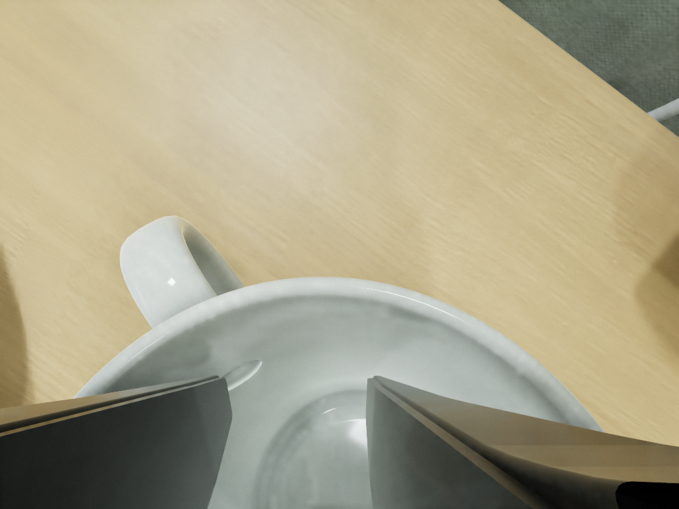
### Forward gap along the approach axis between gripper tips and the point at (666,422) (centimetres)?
Approximately 5.8 centimetres.

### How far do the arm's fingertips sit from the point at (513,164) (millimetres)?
Approximately 137 millimetres.

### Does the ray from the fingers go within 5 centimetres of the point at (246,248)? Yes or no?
Yes.

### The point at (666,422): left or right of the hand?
Right.

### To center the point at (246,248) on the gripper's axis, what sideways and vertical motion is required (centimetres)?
Left: 2.9 centimetres and down: 1.8 centimetres.

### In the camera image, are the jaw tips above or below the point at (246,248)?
Below.

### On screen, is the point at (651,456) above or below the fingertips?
Below.

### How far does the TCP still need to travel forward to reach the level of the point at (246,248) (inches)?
Approximately 3.6 inches.

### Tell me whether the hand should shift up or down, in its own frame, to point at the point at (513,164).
Up.

